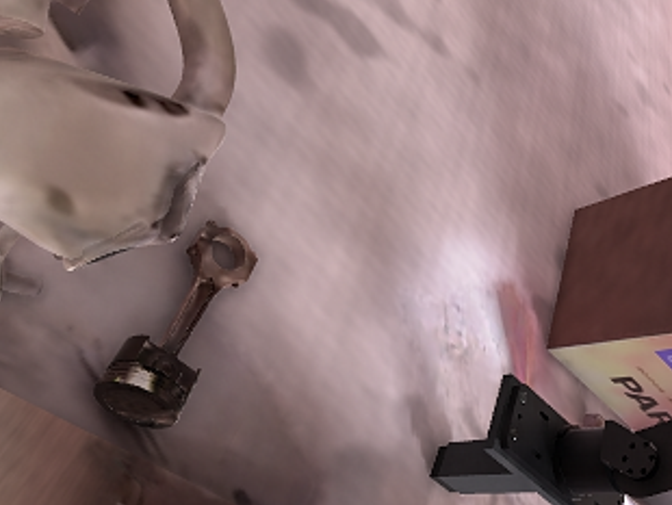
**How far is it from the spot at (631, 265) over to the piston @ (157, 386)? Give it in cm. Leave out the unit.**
71.3

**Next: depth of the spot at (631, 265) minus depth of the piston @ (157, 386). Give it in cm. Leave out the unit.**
38.7

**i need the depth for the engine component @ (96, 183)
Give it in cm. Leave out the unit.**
47.7

